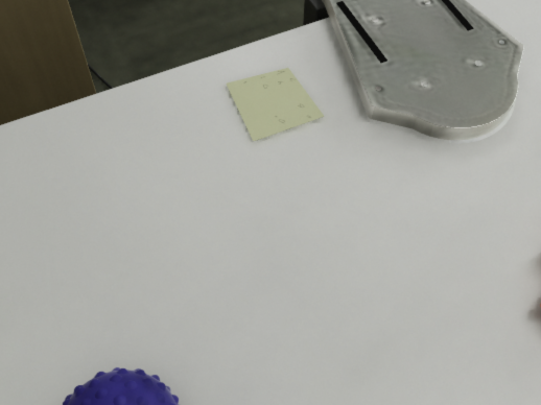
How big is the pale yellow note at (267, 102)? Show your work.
True size: about 7.3 cm
Endpoints: (239, 112), (304, 89)
Apparent size = sqrt((304 - 239)^2 + (112 - 89)^2) = 69 px
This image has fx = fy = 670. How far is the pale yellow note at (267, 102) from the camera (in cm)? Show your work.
Distance = focal length * true size / apparent size = 670 * 7.3 / 69 = 70.9 cm
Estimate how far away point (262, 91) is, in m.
0.687
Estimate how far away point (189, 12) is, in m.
1.756
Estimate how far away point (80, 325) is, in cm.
54.3
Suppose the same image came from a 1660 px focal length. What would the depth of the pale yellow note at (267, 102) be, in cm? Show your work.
Distance = focal length * true size / apparent size = 1660 * 7.3 / 69 = 175.6 cm
